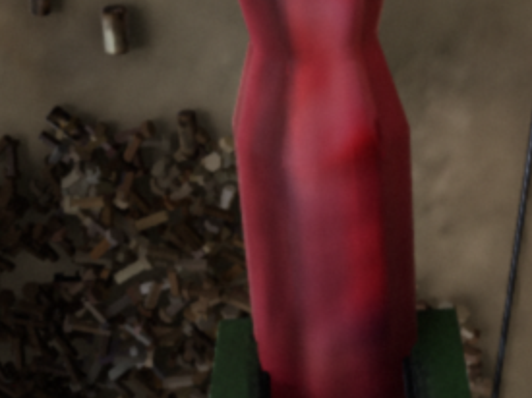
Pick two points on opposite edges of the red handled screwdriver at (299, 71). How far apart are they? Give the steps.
True span ≈ 1.9 cm
Edge pixels: (242, 75), (388, 66)
Apparent span = √((388 - 242)² + (75 - 66)²) = 146 px
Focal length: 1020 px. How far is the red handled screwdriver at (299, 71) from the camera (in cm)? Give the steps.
Depth = focal length · true span / apparent span = 1020 · 1.9 / 146 = 13.3 cm
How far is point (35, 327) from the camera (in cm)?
32.3
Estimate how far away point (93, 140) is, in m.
0.311
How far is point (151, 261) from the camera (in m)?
0.314
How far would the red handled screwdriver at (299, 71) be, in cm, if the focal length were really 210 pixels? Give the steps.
Depth = focal length · true span / apparent span = 210 · 1.9 / 146 = 2.7 cm
